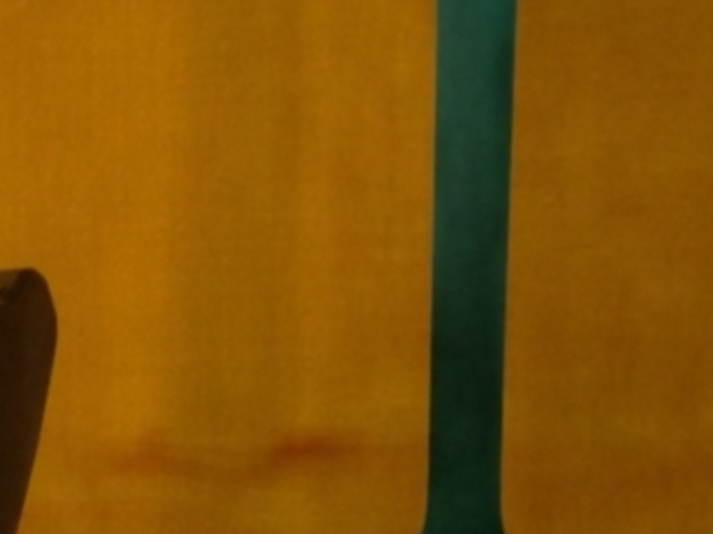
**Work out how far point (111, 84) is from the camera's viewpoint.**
29.2 centimetres

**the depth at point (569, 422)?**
28.9 centimetres

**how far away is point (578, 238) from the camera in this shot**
28.7 centimetres

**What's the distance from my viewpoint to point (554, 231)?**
28.7 centimetres

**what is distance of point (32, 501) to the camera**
29.4 centimetres

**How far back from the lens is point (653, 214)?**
28.6 centimetres

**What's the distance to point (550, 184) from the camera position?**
28.7 centimetres

